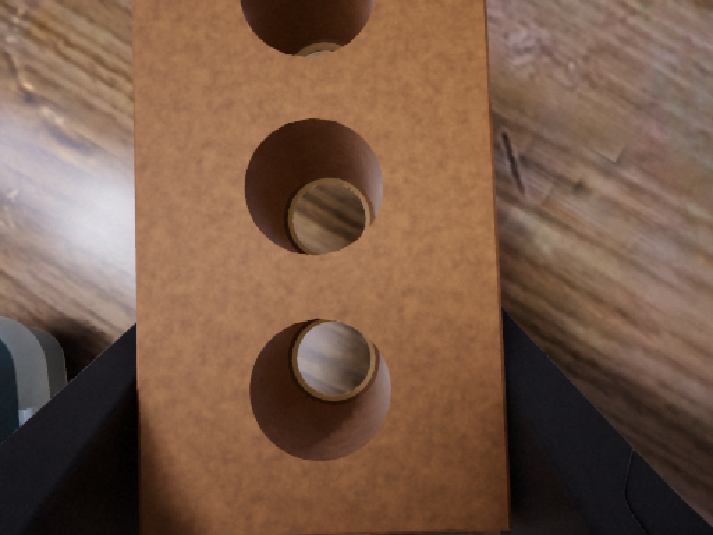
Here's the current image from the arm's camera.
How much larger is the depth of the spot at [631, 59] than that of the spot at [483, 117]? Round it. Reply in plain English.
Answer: Something like 9 centimeters.
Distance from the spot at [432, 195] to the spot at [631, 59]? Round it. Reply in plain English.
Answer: Looks like 13 centimeters.
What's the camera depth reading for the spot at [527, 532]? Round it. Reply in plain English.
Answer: About 7 centimeters.
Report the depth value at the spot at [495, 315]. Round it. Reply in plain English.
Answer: Roughly 7 centimeters from the viewpoint.
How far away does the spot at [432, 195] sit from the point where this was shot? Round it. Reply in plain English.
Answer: The depth is 7 centimeters.
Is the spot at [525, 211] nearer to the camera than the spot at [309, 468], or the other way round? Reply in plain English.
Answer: Pretty sure it's the spot at [309, 468].
